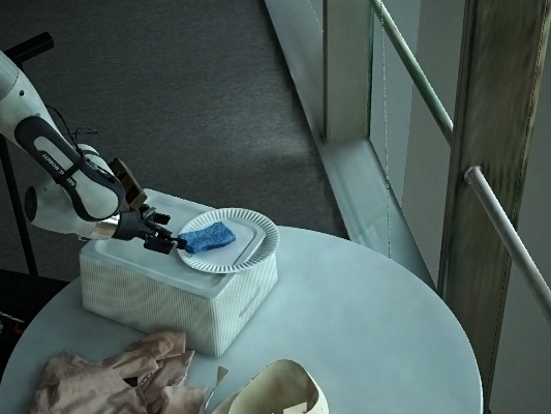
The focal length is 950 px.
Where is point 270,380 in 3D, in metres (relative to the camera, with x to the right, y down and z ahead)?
(-0.010, 0.350, 1.912)

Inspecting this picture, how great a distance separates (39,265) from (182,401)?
5.630 feet

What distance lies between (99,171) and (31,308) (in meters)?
0.765

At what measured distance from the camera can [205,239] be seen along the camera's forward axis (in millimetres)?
2086

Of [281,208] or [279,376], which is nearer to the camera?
[279,376]

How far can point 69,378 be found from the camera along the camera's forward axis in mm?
1955

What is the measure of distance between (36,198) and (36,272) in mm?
712

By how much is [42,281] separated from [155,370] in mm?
592

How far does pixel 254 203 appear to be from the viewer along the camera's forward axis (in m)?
3.701

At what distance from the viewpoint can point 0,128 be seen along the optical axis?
1.655 metres

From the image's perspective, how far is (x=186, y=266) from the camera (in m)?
2.046

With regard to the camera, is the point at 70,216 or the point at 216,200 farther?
the point at 216,200

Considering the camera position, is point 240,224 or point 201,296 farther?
point 240,224

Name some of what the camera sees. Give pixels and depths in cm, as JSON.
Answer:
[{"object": "blue sponge", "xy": [213, 234], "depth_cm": 210.0}, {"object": "white paper plate", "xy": [214, 258], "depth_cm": 206.2}]

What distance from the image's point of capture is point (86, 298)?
7.071 feet

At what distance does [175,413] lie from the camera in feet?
6.106

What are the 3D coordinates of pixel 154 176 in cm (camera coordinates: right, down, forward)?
(-49.3, -12.4, 386.4)

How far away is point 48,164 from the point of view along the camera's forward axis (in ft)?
5.502
